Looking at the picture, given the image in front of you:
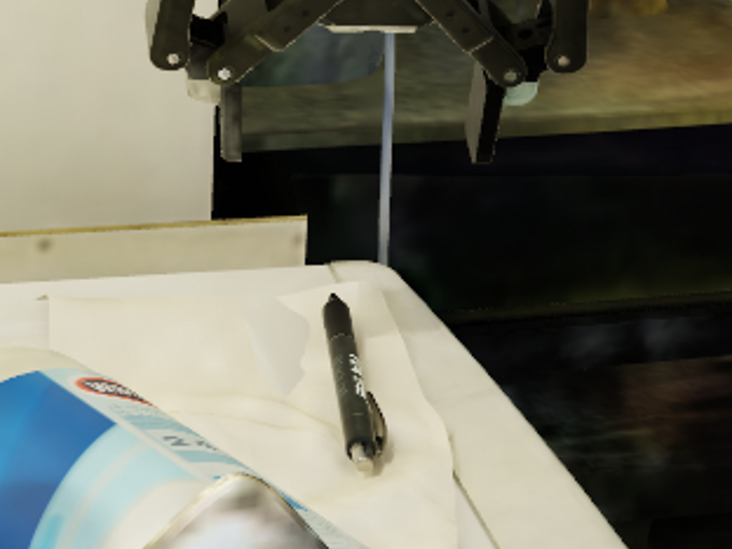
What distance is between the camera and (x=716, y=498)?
186.1 cm

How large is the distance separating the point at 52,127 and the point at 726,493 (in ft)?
2.725

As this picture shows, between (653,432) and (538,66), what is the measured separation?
0.998m

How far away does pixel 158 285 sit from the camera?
106.9 centimetres

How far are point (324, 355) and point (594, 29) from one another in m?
0.668

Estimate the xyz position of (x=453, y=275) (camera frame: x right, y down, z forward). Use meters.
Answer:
(0.053, 0.001, 1.591)

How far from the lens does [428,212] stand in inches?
61.76

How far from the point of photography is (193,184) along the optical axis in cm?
119.5

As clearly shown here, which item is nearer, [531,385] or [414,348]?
[414,348]

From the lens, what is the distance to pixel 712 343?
1.632 metres

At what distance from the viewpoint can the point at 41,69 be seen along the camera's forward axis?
3.788 feet

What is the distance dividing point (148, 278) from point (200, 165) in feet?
0.421

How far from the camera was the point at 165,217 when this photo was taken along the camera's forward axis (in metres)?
1.197

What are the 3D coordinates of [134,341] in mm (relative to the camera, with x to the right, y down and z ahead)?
(-89, 26, 1017)

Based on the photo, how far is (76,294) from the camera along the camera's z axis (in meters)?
1.057
